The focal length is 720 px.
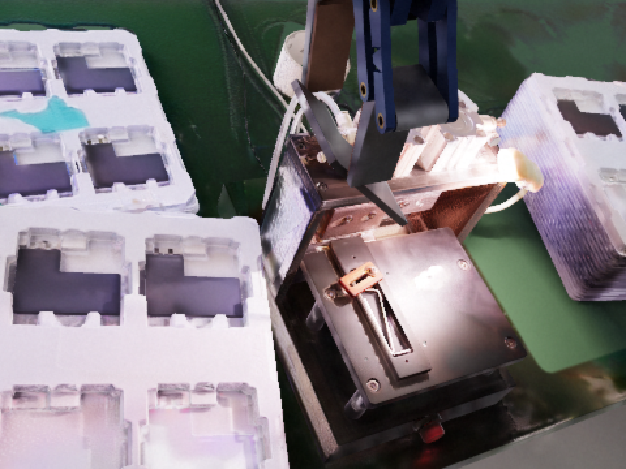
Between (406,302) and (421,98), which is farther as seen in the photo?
(406,302)

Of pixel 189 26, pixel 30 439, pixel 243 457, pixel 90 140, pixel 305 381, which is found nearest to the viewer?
pixel 30 439

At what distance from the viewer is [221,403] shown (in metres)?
0.55

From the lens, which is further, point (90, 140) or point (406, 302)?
point (90, 140)

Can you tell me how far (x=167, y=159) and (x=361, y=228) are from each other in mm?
248

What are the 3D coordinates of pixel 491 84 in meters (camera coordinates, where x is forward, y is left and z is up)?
(1.068, -0.266, 0.225)

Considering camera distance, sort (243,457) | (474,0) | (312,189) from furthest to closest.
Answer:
(474,0) → (312,189) → (243,457)

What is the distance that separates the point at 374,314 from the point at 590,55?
0.80 meters

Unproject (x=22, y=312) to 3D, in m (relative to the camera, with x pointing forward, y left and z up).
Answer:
(0.544, 0.220, -0.059)

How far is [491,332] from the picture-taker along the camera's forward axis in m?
0.65

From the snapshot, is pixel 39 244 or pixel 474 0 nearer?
pixel 39 244

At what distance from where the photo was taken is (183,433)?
52.6cm

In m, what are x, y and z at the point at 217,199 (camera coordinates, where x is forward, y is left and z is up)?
(0.781, 0.104, 0.038)

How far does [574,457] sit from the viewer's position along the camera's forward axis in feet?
5.36

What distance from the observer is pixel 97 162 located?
0.75 meters

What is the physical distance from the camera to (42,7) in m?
0.89

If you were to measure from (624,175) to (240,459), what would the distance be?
0.58 metres

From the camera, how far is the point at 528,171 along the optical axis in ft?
1.89

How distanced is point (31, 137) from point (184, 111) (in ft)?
0.59

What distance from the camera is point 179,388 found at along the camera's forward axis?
1.783ft

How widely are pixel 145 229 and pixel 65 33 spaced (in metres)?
0.36

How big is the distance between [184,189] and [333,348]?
0.775 feet

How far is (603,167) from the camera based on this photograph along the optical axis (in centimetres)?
83.9
